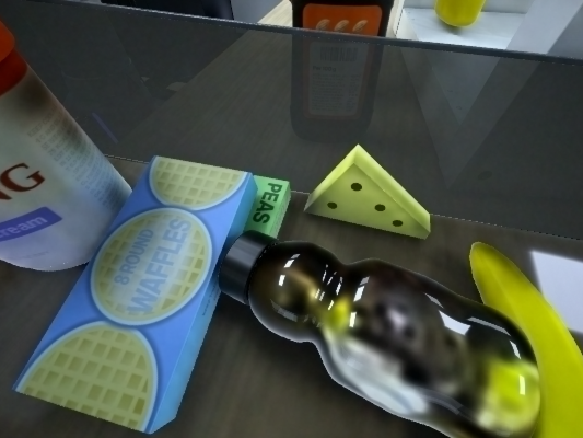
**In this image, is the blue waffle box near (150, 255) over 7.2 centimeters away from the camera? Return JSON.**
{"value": true}

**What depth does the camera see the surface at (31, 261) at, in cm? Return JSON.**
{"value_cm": 15.4}

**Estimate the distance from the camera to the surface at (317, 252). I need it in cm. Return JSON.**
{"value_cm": 12.0}

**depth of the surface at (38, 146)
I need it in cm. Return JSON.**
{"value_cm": 12.4}

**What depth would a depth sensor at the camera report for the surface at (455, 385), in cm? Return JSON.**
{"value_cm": 8.3}

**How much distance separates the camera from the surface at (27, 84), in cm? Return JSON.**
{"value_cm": 12.0}

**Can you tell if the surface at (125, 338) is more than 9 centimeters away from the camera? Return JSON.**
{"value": true}

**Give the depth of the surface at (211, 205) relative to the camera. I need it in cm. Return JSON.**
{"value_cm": 14.6}

